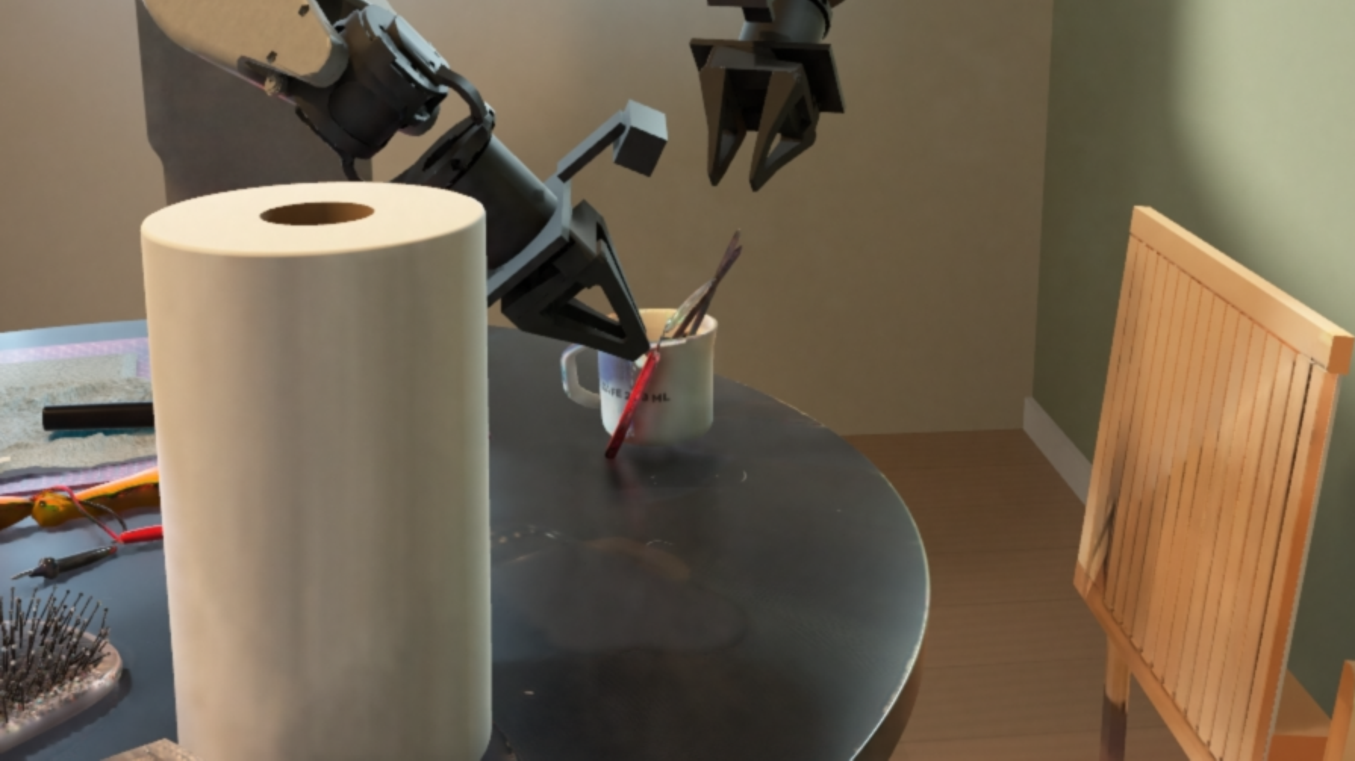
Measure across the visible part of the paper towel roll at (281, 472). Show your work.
Physical size ≈ 12.0 cm
Endpoints: (159, 474), (488, 470)
Apparent size = √((488 - 159)² + (474 - 470)²) = 329 px
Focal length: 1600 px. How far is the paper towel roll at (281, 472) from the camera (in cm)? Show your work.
Depth = focal length · physical size / apparent size = 1600 · 12.0 / 329 = 58.4 cm
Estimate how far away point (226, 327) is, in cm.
55.4
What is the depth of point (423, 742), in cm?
61.6
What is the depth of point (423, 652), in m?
0.607
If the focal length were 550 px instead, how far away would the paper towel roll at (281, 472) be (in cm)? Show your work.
Depth = focal length · physical size / apparent size = 550 · 12.0 / 329 = 20.1 cm
